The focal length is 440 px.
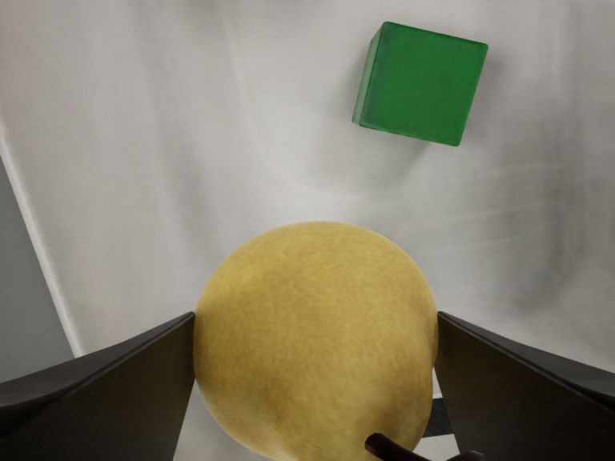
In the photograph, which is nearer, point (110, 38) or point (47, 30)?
point (47, 30)

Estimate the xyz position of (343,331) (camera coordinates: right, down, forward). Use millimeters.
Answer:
(7, 21, 90)

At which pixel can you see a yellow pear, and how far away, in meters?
(314, 334), 0.091 meters

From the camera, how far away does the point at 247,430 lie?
4.16 inches

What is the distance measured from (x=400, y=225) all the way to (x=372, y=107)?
71 millimetres

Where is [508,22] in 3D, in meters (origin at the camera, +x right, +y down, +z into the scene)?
(0.089, -0.092, 0.192)

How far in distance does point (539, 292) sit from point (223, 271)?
0.564ft

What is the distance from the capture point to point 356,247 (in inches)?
4.59

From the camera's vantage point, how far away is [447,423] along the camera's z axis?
1.148 metres

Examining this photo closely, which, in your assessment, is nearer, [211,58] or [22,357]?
[211,58]

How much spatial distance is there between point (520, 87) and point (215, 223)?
0.157 metres

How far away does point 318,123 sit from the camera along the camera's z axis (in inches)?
8.06

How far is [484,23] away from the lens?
7.57 inches

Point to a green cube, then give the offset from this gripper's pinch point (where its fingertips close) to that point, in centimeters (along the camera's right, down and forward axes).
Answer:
(430, 72), offset (4.3, -8.5, 2.9)

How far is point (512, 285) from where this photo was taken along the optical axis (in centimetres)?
22.2

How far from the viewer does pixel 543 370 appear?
7.3cm

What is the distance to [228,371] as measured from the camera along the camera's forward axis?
105 mm

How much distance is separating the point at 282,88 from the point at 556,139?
0.129 m
